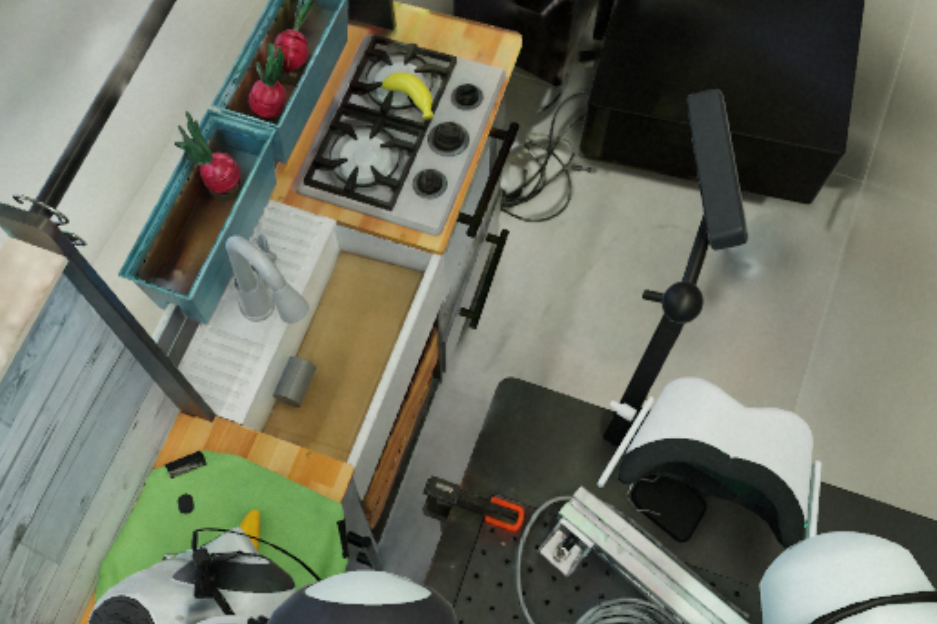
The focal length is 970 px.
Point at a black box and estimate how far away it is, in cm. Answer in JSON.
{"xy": [761, 30], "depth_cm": 192.9}
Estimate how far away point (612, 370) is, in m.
1.858
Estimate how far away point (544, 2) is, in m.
1.936
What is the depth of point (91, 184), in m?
2.138
